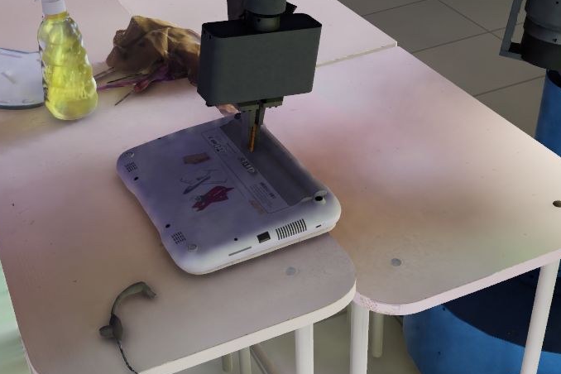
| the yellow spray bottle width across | 0.069 m |
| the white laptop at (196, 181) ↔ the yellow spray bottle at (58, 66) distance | 0.304 m |
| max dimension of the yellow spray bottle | 0.158 m |
